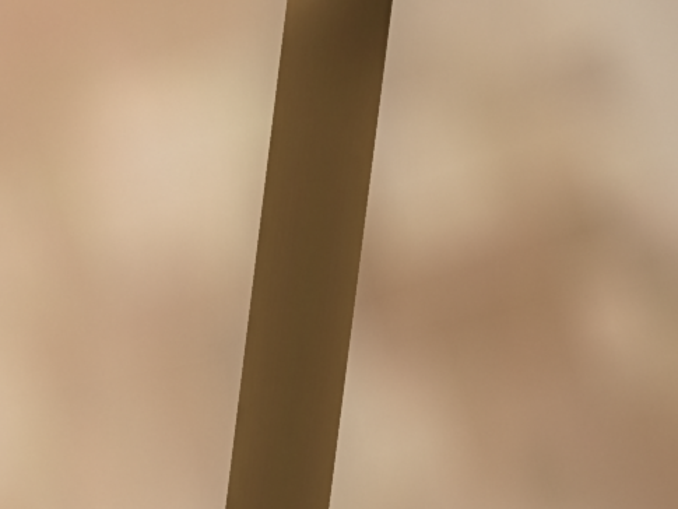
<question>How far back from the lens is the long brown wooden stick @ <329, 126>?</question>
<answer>I'd estimate 110 mm.</answer>
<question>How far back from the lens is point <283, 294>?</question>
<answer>I'd estimate 111 mm.</answer>
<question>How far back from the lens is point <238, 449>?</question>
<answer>I'd estimate 112 mm.</answer>
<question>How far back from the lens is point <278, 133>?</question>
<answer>I'd estimate 110 mm.</answer>
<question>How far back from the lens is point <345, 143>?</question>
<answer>I'd estimate 110 mm.</answer>
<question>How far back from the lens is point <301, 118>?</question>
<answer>I'd estimate 110 mm.</answer>
